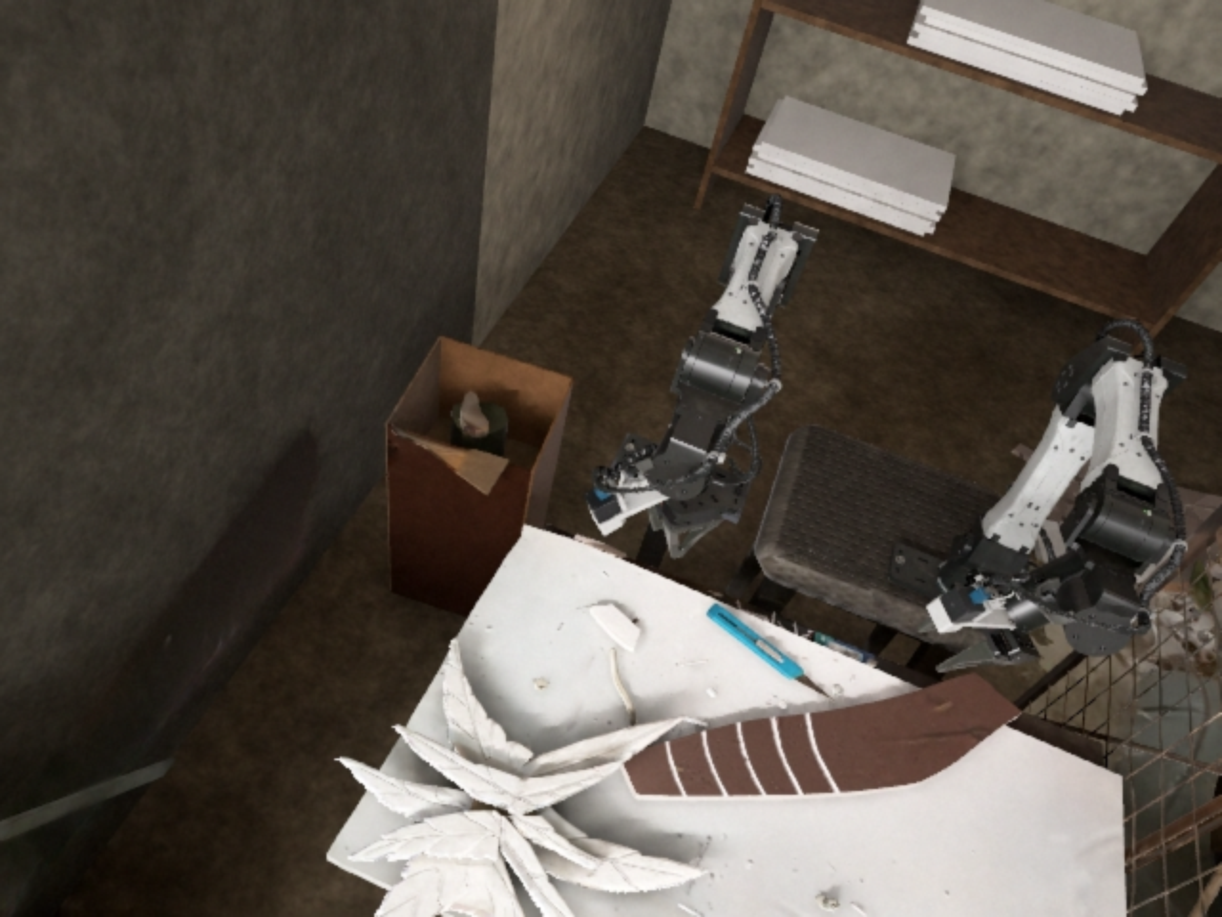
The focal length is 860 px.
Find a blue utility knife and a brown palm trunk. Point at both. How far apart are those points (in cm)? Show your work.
Blue utility knife: at (739, 633), depth ~ 114.8 cm
Brown palm trunk: at (963, 705), depth ~ 113.2 cm
Offset across the image ~ 30.6 cm
Depth offset = 114.8 - 113.2 = 1.6 cm
Distance = sqrt(offset across the image**2 + depth offset**2) = sqrt(30.6**2 + 1.6**2) = 30.6 cm
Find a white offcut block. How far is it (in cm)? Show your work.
Location: (625, 627)
Edge pixels: (597, 605), (635, 643)
Size in pixels = sqrt((635 - 597)**2 + (643 - 605)**2) = 54 px
True size ~ 7.0 cm
Depth = focal length * true size / size in pixels = 860 * 7.0 / 54 = 111.5 cm
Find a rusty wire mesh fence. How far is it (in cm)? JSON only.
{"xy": [1188, 833], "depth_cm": 99.4}
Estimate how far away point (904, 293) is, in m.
2.706
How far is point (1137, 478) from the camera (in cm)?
87.0
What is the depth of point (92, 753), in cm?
120.3
